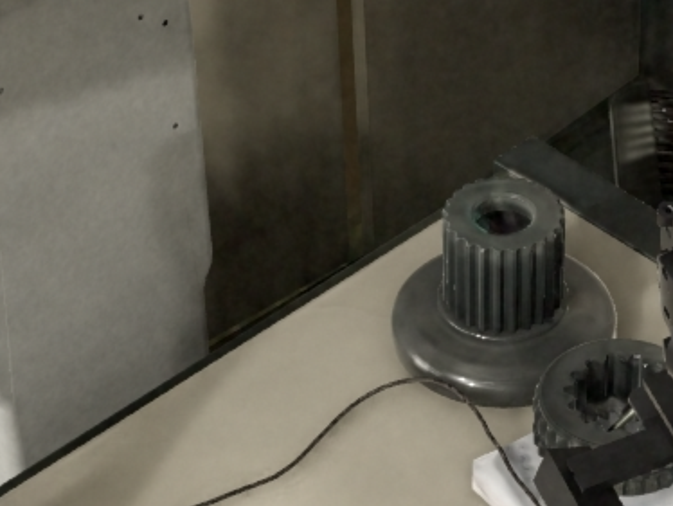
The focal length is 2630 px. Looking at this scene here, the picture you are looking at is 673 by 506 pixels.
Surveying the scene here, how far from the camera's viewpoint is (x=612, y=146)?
2868 millimetres

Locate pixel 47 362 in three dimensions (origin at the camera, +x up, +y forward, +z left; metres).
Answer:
(-0.067, 1.624, 0.177)

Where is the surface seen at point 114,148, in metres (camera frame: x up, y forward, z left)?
(0.062, 1.576, 0.132)

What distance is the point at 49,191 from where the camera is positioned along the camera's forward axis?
61.19 inches

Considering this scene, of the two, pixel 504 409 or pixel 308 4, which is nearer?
pixel 504 409

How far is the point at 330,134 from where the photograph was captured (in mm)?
2554

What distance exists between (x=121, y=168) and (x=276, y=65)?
2.884 ft

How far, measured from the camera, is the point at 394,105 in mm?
2567

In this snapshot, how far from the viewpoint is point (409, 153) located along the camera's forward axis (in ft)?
8.60

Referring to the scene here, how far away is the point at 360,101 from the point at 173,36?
3.212ft

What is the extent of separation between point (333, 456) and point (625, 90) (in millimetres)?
1479

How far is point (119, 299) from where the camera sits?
1.64 meters

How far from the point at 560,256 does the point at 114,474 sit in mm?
281

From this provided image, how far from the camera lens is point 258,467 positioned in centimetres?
148.1

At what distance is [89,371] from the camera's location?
1656mm

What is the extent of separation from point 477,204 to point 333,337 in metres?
0.13

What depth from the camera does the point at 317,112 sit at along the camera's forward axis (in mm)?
2526

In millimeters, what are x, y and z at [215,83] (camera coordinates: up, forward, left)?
(155, 2413, 111)

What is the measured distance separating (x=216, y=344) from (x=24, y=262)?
1099 mm
